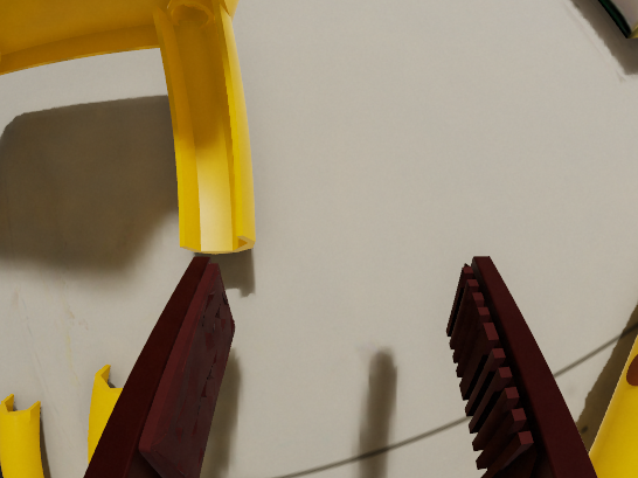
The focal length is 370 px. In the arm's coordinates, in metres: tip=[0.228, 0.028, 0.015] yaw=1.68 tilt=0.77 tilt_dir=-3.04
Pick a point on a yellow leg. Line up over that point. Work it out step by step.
Yellow leg: pixel (219, 154)
Where the gripper would land: (343, 300)
Offset right in the picture ≈ -0.042 m
Offset up in the picture ≈ 0.049 m
Picture right, in the arm's axes = (cos(yaw), sin(yaw)) = (cos(1.68), sin(1.68)) = (-0.109, 0.994)
Picture up, in the arm's axes = (-sin(yaw), cos(yaw)) = (-0.994, -0.109)
Move = offset right × picture right + offset up × picture up = -0.042 × (-0.109, 0.994) + 0.049 × (-0.994, -0.109) = (-0.044, -0.047) m
Target = tip + move = (0.228, 0.028) + (-0.044, -0.047) = (0.184, -0.019) m
Length of the move = √((-0.044)² + (-0.047)²) = 0.064 m
Already lined up (within 0.02 m)? 0.064 ≥ 0.02, so no
